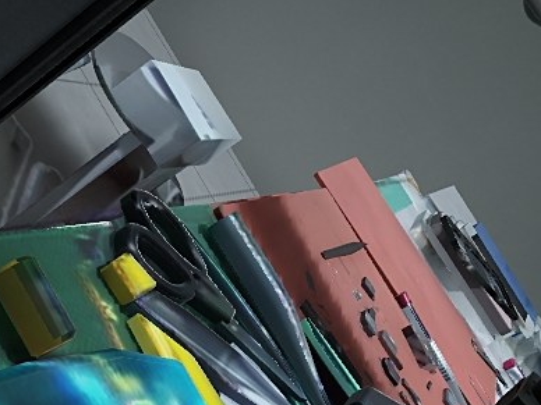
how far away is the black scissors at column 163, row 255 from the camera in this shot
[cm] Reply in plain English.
Looks like 42.5 cm.
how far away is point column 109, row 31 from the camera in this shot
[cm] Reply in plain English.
Looks like 109.1 cm.
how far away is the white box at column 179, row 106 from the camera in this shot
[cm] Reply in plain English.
Looks like 158.3 cm.
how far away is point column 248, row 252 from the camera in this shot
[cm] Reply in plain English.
Looks like 49.8 cm.
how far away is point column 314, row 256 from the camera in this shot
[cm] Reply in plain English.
Looks like 64.0 cm.
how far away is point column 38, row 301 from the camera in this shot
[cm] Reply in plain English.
Looks like 29.8 cm.
